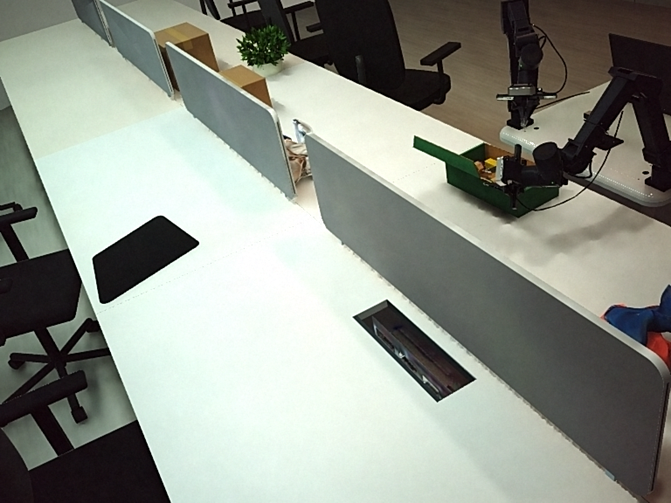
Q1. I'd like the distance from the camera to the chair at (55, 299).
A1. ~2.50 meters

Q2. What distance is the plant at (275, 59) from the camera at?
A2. ~3.26 meters

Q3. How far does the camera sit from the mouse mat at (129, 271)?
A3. ~2.07 meters

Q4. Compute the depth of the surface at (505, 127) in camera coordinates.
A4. ~2.41 meters

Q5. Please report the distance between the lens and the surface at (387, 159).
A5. ~2.38 meters

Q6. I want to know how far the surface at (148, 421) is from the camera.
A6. ~1.53 meters

